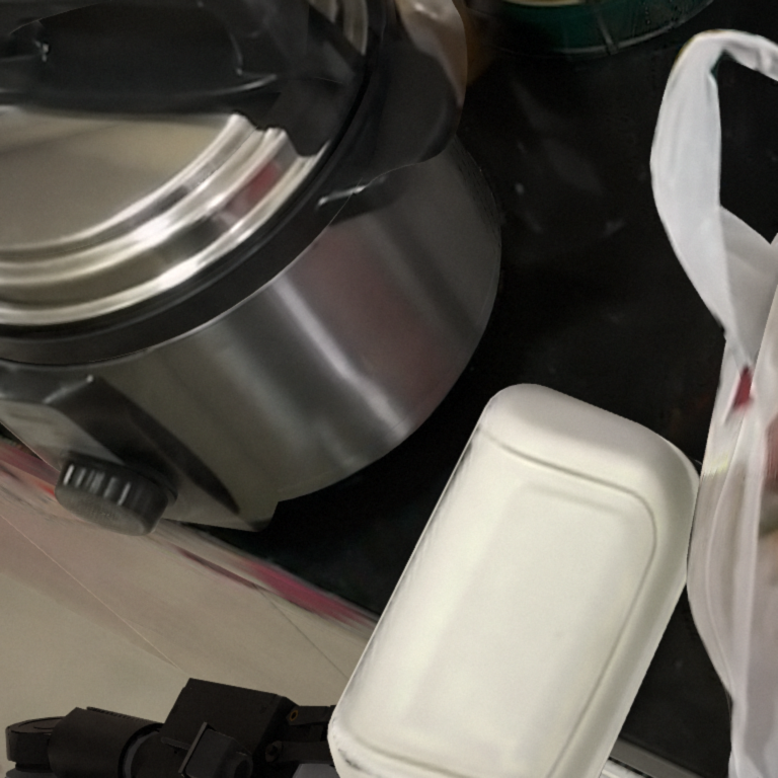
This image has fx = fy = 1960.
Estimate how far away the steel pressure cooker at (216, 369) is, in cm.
93.8
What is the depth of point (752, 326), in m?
0.698
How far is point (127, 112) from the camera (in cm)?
84.3
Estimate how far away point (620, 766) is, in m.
0.958
